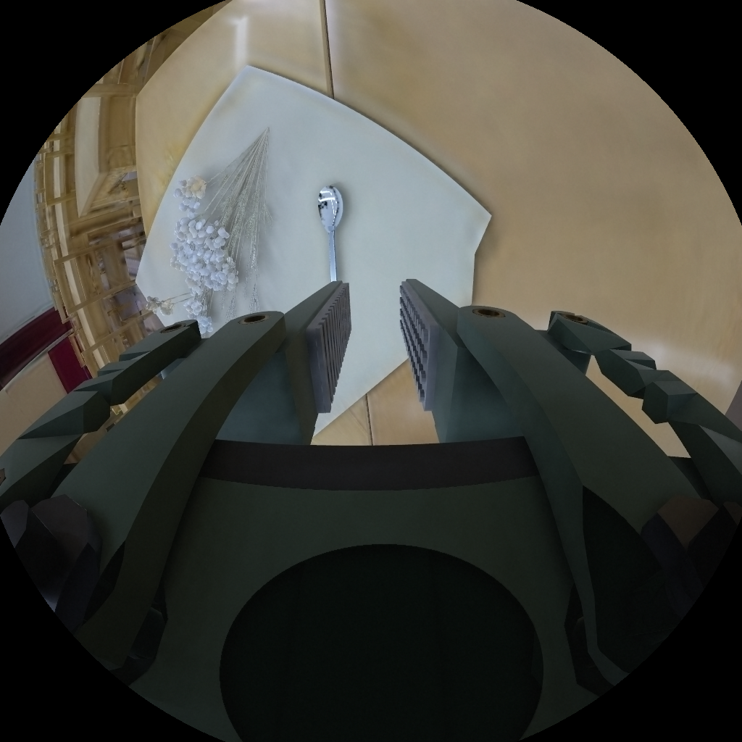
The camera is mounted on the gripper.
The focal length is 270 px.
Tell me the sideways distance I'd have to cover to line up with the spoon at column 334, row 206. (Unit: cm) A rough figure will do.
About 4 cm left, I think.
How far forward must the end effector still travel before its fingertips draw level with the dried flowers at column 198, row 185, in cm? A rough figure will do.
Approximately 18 cm.
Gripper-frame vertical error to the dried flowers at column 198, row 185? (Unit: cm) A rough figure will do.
It's 12 cm up in the gripper's frame.
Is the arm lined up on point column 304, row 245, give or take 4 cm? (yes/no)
no
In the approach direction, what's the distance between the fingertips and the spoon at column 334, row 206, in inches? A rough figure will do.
Estimated 6 in.
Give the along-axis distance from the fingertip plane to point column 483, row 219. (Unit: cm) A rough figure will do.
Looks like 10 cm.
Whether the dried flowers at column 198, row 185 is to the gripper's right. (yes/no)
no
